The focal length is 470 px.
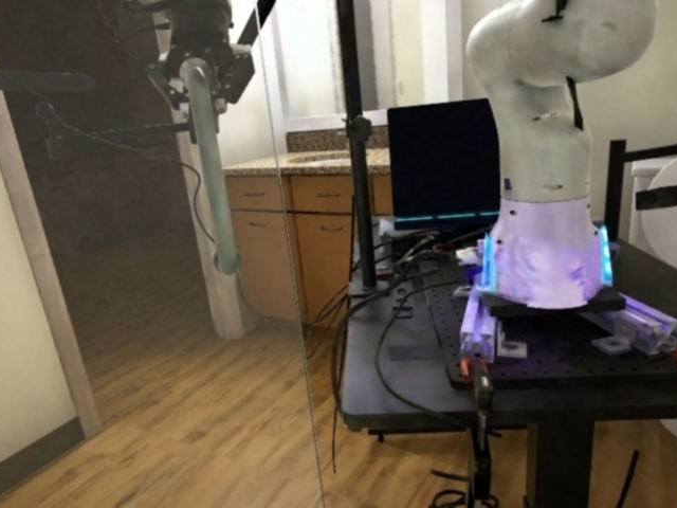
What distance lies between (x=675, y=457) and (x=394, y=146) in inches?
49.05

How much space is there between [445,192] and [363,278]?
379mm

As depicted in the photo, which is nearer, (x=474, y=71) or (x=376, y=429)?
(x=474, y=71)

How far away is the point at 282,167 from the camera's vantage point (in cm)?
201.7

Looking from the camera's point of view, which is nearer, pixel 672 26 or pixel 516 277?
pixel 516 277

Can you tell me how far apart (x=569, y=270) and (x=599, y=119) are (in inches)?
60.44

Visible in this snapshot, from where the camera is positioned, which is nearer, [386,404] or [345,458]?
[386,404]

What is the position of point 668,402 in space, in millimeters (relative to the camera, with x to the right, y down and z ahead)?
(363, 164, 527)

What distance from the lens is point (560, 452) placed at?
65.1 cm

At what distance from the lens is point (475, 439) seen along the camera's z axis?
21.83 inches

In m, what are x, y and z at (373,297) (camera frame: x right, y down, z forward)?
(0.061, 0.075, 0.809)

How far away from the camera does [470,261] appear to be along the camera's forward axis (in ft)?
2.425

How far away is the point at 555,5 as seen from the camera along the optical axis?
50.4cm

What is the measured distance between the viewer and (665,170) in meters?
1.602

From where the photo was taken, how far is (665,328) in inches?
23.14

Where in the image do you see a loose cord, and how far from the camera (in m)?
[447,418], 0.540 m

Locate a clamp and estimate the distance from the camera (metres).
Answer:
(482, 457), 0.527 metres

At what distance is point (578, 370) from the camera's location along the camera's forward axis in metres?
0.580

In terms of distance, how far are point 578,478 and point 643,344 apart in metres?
0.217
